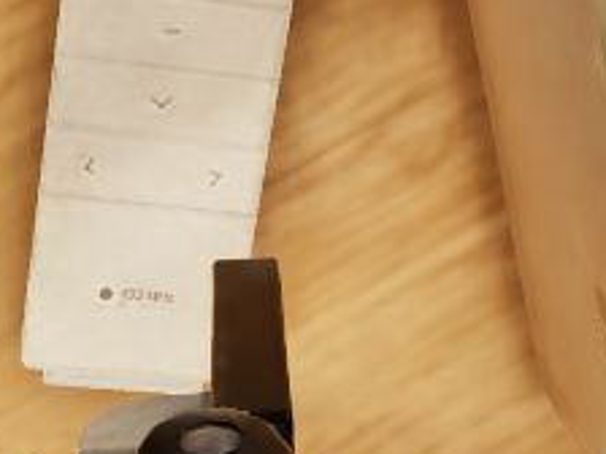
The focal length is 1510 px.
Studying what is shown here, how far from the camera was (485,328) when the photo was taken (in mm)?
331

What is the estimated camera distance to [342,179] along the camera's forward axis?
12.30 inches

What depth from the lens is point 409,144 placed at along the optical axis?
312 mm

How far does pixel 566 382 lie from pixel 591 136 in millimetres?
100

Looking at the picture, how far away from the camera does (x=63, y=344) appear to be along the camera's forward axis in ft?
0.98

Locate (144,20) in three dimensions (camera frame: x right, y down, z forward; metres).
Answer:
(-0.029, -0.038, 0.277)

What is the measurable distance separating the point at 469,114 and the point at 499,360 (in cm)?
5.8

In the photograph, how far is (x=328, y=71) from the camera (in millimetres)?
303

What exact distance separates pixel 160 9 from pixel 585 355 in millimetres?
100

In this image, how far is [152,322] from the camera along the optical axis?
300 mm

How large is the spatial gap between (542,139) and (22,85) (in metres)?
0.10

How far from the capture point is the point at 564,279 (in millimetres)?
274

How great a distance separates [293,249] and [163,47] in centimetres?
5.8

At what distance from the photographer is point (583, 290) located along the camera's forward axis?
0.26 m

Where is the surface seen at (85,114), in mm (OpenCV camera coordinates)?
(-41, -21, 282)

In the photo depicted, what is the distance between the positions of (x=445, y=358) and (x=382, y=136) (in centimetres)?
5.4

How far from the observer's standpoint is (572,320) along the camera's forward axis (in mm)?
278

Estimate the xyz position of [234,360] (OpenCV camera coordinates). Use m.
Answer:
(-0.006, 0.012, 0.140)
